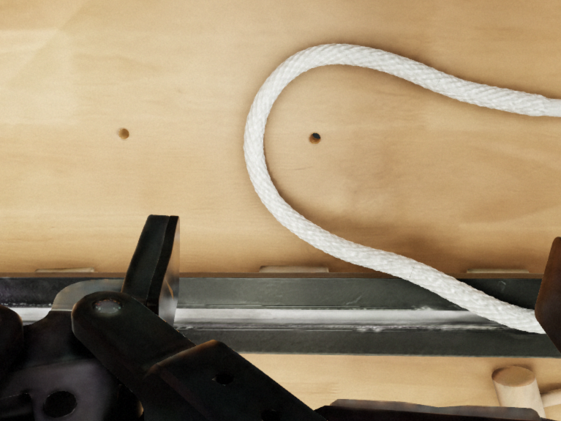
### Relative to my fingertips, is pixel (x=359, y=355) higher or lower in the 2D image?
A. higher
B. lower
B

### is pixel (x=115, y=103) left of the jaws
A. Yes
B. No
A

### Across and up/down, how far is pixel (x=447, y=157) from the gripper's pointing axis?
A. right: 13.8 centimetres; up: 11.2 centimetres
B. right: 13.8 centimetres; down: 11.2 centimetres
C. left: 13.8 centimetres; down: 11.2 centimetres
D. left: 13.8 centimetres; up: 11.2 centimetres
B

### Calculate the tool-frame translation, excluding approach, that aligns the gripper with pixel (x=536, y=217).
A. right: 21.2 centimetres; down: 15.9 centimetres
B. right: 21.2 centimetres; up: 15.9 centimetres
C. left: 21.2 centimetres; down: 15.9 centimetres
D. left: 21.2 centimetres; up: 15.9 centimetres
A

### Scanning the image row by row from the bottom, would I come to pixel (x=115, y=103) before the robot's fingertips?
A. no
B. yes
A

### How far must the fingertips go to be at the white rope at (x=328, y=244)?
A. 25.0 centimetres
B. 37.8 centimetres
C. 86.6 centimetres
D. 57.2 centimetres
B

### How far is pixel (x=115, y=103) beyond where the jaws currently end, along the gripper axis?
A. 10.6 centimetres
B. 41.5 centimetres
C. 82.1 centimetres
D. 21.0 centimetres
B

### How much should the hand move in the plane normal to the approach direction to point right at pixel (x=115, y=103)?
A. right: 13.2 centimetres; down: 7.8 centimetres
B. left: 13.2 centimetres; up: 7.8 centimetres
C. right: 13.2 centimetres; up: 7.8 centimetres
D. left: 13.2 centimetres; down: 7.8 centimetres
D

